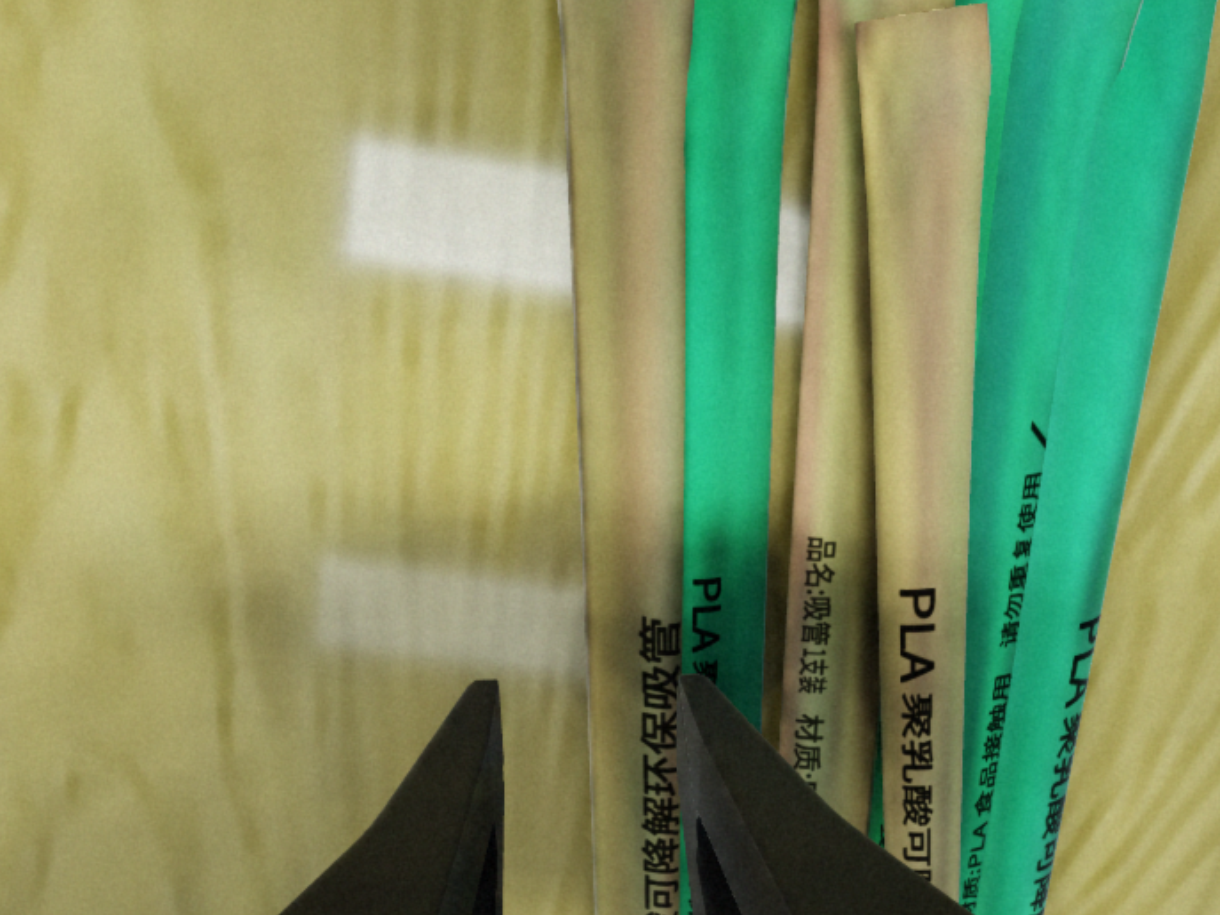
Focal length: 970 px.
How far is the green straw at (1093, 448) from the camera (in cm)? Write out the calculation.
Physical size ~ 1.0 cm
Endpoints: (1048, 439), (1130, 456)
Apparent size = sqrt((1130 - 1048)**2 + (456 - 439)**2) = 84 px
Distance = focal length * physical size / apparent size = 970 * 1.0 / 84 = 11.5 cm
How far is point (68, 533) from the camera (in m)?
0.124
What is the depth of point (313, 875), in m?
0.148
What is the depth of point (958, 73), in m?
0.094
